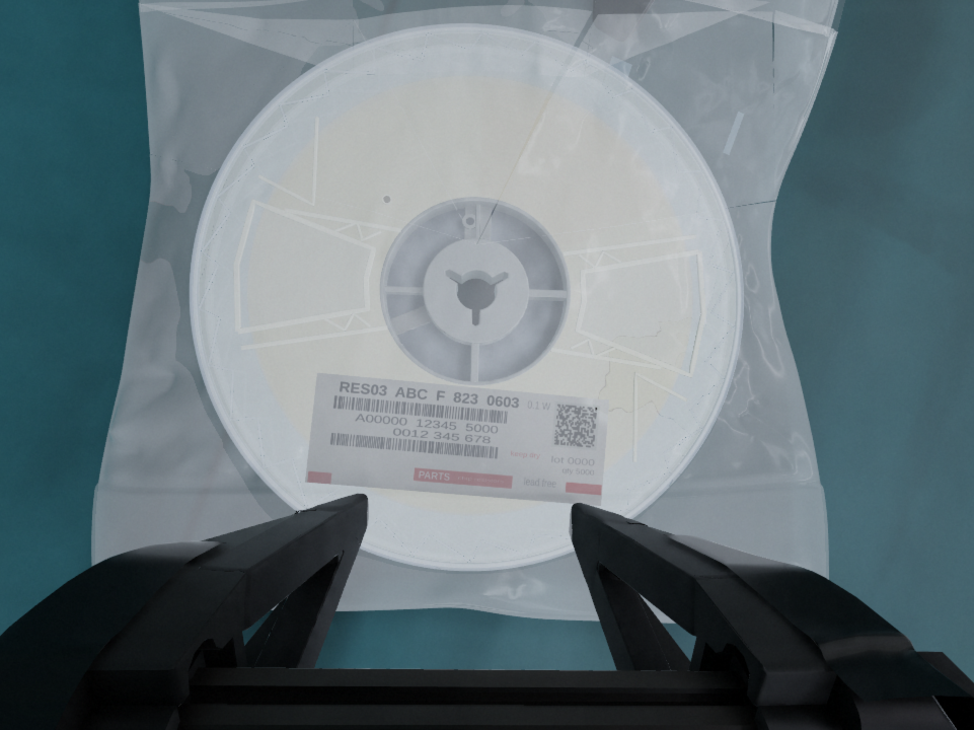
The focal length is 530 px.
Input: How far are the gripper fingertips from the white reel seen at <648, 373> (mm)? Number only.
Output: 73
